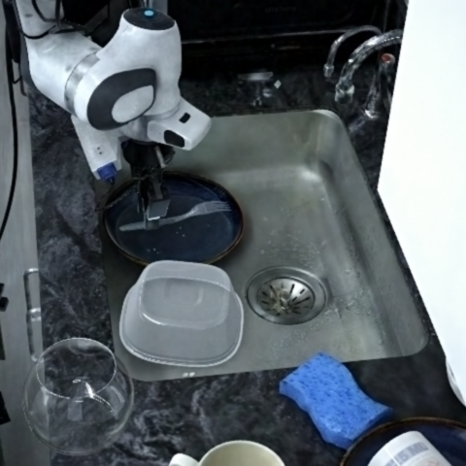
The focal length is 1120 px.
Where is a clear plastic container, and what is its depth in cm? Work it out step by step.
Location: (169, 298)
Edge pixels: (122, 307), (243, 319)
Size in the image = sqrt((243 - 122)^2 + (319 - 307)^2) = 122 px
Real size ≈ 17.5 cm
Distance = focal length * real size / size in the image = 1120 * 17.5 / 122 = 160.7 cm
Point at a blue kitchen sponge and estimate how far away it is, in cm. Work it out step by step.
Location: (345, 416)
Edge pixels: (313, 421), (356, 381)
Size in the image = sqrt((356 - 313)^2 + (421 - 381)^2) = 59 px
Real size ≈ 7.1 cm
Distance = focal length * real size / size in the image = 1120 * 7.1 / 59 = 134.8 cm
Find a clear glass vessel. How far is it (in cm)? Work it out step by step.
Location: (58, 388)
Edge pixels: (78, 337), (78, 455)
Size in the image = 455 - 337 = 118 px
Real size ≈ 13.0 cm
Distance = focal length * real size / size in the image = 1120 * 13.0 / 118 = 123.4 cm
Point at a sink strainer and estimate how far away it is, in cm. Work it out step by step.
Location: (297, 298)
Edge pixels: (257, 298), (313, 298)
Size in the image = 313 - 257 = 56 px
Real size ≈ 8.4 cm
Distance = focal length * real size / size in the image = 1120 * 8.4 / 56 = 168.0 cm
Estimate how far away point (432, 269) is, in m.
0.78
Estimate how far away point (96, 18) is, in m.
1.93
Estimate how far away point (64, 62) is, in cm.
146.1
